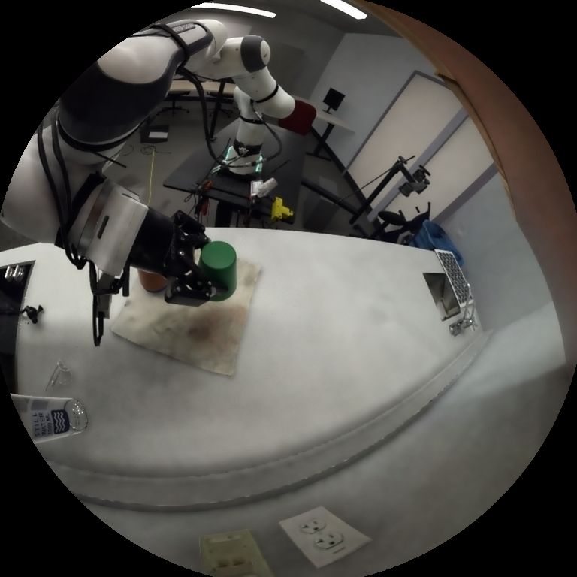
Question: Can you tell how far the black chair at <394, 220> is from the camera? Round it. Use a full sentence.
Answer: Looking through the camera, the black chair at <394, 220> is about 70 inches away.

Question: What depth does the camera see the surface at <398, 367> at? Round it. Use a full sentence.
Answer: The surface at <398, 367> is at a depth of 22 inches.

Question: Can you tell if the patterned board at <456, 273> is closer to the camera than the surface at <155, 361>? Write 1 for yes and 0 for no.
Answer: 0

